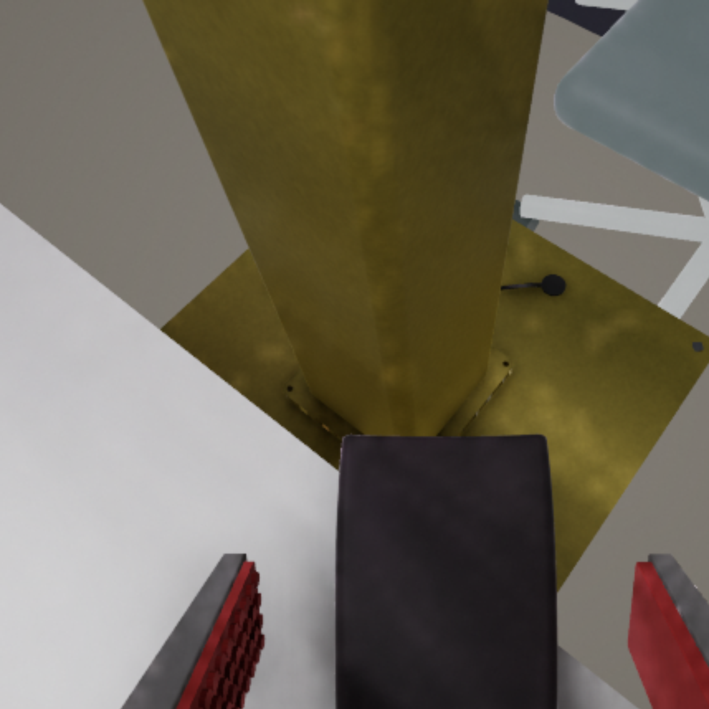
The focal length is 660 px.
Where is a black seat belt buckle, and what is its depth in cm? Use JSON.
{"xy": [445, 628], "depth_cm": 13.8}
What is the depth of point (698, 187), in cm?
62.8
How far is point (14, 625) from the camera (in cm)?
16.8
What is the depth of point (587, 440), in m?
0.670
